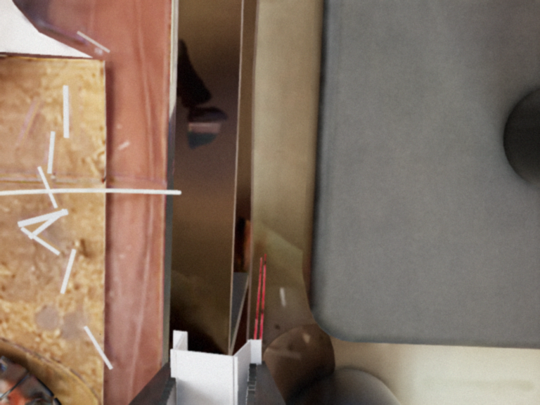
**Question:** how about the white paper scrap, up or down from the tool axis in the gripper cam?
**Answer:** Nudge it up.

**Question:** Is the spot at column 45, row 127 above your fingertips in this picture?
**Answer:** Yes.

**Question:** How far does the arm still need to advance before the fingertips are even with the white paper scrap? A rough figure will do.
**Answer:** That'd be 17 cm.

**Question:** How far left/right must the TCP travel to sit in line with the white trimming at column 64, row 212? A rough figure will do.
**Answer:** 8 cm to the left, roughly.

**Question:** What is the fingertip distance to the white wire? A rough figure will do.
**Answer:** Around 17 cm to the white wire.

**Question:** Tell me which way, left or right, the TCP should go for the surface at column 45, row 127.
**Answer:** Hmm, left.

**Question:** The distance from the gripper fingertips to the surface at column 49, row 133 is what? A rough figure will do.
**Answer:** Looks like 18 cm.

